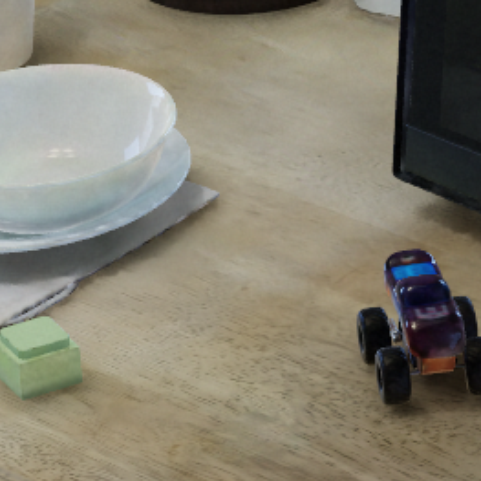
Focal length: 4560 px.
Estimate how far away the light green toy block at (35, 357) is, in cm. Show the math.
True size ~ 3.6 cm
Opposite edges: (25, 322), (46, 392)
Size in pixels = sqrt((46 - 25)**2 + (392 - 322)**2) = 73 px
Depth = focal length * true size / size in pixels = 4560 * 3.6 / 73 = 224.9 cm
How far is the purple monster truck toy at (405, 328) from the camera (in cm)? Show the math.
True size ~ 5.7 cm
Opposite edges: (357, 335), (477, 318)
Size in pixels = sqrt((477 - 357)**2 + (335 - 318)**2) = 121 px
Depth = focal length * true size / size in pixels = 4560 * 5.7 / 121 = 214.8 cm
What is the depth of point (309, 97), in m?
2.402
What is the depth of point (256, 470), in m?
2.058
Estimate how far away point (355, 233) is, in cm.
225.9
